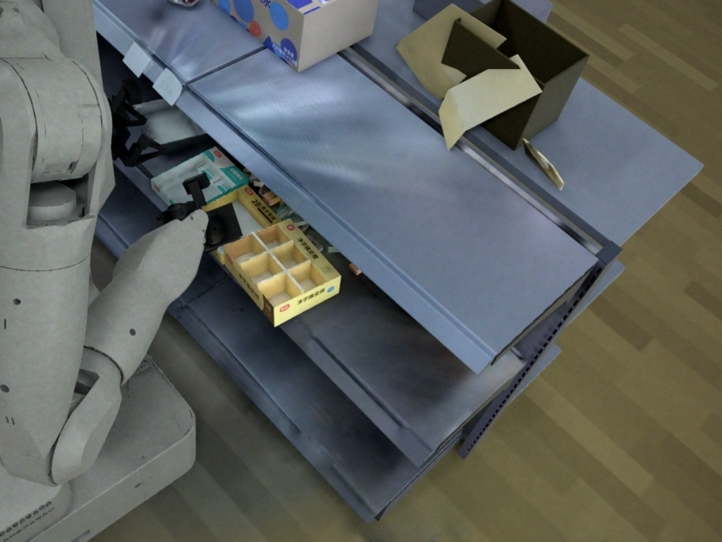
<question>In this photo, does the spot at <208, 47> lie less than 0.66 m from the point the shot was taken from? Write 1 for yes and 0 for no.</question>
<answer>0</answer>
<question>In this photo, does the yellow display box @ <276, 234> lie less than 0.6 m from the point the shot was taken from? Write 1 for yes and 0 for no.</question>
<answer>0</answer>
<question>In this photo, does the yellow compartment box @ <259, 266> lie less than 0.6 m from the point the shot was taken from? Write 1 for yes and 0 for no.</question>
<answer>0</answer>
